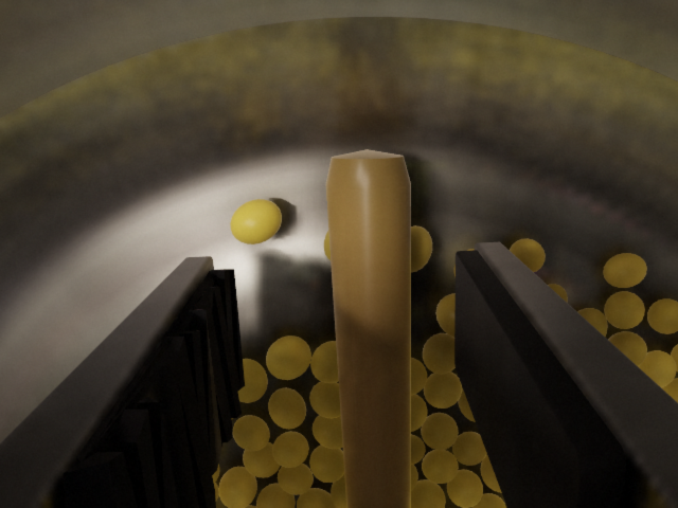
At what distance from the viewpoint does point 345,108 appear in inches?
3.62

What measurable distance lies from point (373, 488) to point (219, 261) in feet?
0.15

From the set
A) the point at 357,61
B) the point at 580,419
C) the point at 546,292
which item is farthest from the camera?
the point at 357,61

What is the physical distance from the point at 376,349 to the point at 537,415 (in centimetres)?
3.8

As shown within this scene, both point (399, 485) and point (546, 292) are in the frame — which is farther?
point (399, 485)

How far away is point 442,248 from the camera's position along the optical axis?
0.10m

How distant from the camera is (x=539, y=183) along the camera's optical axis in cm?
9.7

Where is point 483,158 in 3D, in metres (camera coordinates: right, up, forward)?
(0.024, 0.016, 0.096)

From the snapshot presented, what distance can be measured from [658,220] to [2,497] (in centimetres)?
9.9

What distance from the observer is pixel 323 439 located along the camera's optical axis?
10.2 centimetres

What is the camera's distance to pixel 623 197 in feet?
0.32

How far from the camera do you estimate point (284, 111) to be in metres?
0.09

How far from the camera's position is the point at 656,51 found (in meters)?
0.08

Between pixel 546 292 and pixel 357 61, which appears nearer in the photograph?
pixel 546 292

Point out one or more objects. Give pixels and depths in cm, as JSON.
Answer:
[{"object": "wooden utensil", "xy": [377, 338], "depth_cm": 8.4}]

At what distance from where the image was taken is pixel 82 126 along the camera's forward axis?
3.46 inches

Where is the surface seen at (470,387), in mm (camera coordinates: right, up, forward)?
(17, -18, 77)

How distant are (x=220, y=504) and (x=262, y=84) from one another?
7.8 centimetres
